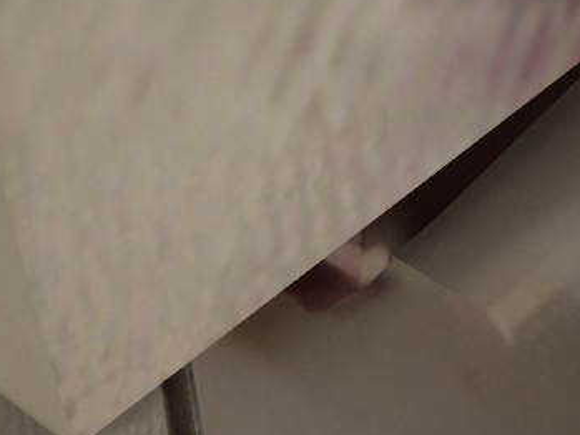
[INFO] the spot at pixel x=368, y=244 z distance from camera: 34 cm
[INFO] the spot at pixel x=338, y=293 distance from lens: 35 cm
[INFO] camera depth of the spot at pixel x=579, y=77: 37 cm
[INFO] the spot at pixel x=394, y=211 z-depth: 35 cm
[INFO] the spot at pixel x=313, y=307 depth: 36 cm
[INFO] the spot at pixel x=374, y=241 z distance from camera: 35 cm
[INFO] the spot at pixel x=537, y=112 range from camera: 37 cm
